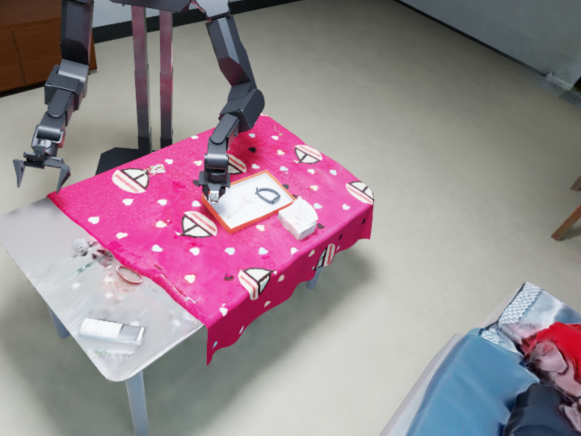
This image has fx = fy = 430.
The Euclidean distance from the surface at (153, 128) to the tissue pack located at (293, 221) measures 1.8 m.
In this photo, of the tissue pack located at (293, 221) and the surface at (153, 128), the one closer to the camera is the tissue pack located at (293, 221).
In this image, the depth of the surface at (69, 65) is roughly 1.5 m.
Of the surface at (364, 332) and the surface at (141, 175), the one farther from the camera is the surface at (364, 332).
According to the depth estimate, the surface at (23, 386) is 1.7 m from the camera.
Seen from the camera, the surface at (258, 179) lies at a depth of 1.7 m.
